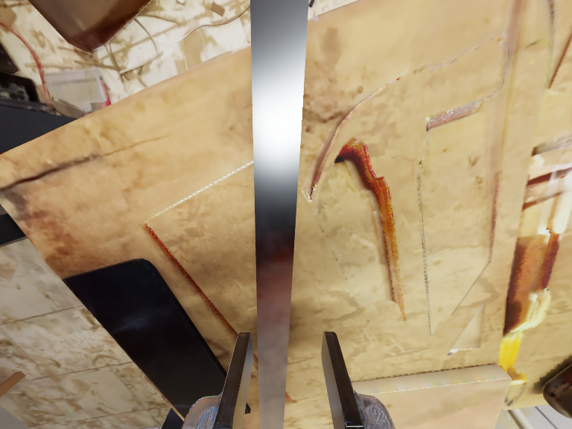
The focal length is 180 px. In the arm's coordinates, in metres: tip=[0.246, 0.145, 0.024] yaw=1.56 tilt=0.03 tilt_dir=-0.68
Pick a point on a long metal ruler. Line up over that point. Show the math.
Long metal ruler: at (273, 296)
Going straight down, the gripper lands at: (287, 296)
Gap right in the picture ≈ -0.011 m
Gap up in the picture ≈ 0.000 m
Picture right, in the arm's axes = (cos(yaw), sin(yaw)) = (cos(1.56), sin(1.56)) = (0.011, 1.000)
Picture up, in the arm's axes = (-sin(yaw), cos(yaw)) = (-1.000, 0.011)
Move = gap right × picture right + gap up × picture up = -0.011 × (0.011, 1.000) + 0.000 × (-1.000, 0.011) = (0.000, -0.011) m
Target = tip + move = (0.246, 0.145) + (0.000, -0.011) = (0.246, 0.134) m
Length of the move = √(0.000² + (-0.011)²) = 0.011 m
Lined up before the move (within 0.02 m)? 0.011 < 0.02, so yes
